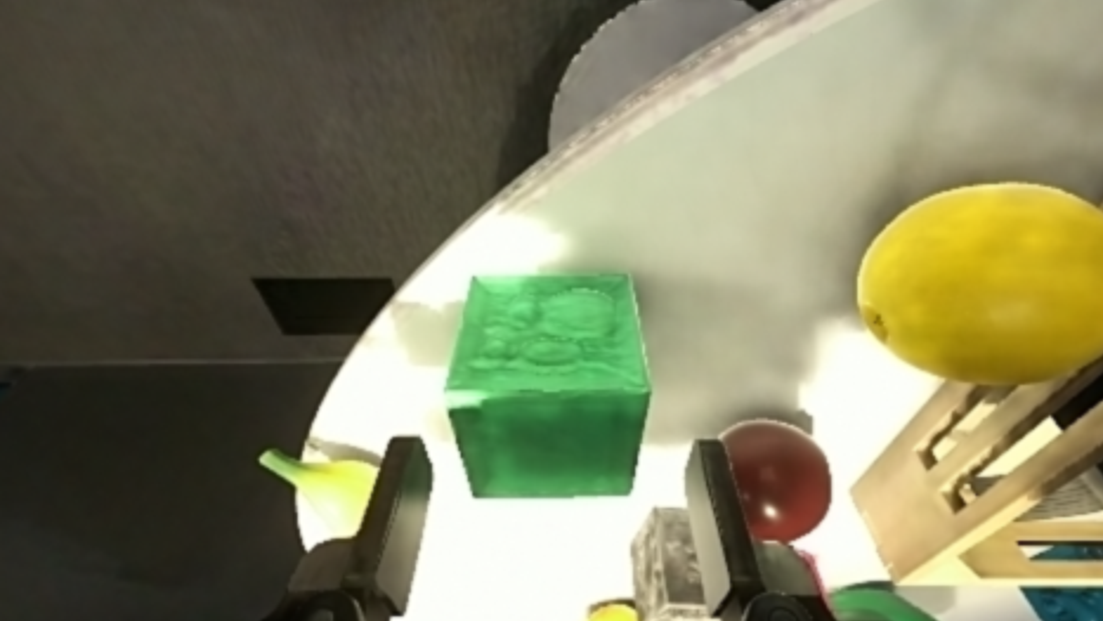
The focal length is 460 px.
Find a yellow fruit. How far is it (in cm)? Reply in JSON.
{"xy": [1016, 256], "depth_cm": 10.1}
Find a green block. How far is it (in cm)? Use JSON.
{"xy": [544, 423], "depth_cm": 12.9}
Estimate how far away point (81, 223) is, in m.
1.294
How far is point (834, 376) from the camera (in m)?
0.193
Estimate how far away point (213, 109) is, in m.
1.088
